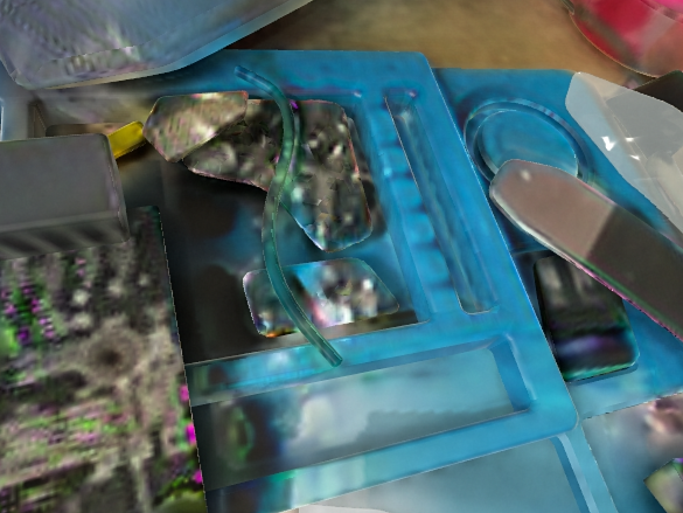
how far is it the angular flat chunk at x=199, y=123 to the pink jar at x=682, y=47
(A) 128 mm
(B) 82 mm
A

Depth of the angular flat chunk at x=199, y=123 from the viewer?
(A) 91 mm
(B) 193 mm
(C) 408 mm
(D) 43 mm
A

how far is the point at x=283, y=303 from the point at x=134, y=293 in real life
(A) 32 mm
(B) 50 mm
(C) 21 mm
C

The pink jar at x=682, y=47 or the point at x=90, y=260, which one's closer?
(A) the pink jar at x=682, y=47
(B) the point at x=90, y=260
B

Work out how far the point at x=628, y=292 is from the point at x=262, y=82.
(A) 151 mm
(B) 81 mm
B

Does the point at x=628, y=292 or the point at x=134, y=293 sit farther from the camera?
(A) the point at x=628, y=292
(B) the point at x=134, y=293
A

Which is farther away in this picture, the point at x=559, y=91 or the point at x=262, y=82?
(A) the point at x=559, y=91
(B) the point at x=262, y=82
A

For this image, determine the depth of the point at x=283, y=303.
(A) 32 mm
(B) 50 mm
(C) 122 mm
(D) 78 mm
D

